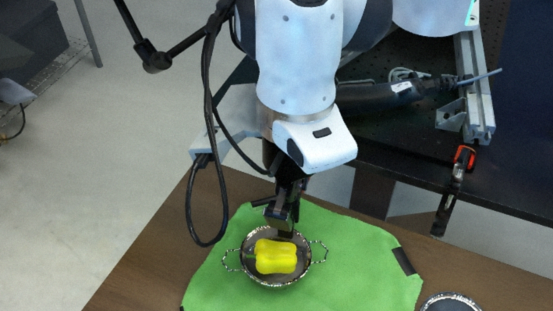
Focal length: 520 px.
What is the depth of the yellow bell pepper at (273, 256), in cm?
69.7
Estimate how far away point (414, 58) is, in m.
0.970
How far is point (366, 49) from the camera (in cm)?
62.0
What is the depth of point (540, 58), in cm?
101.8
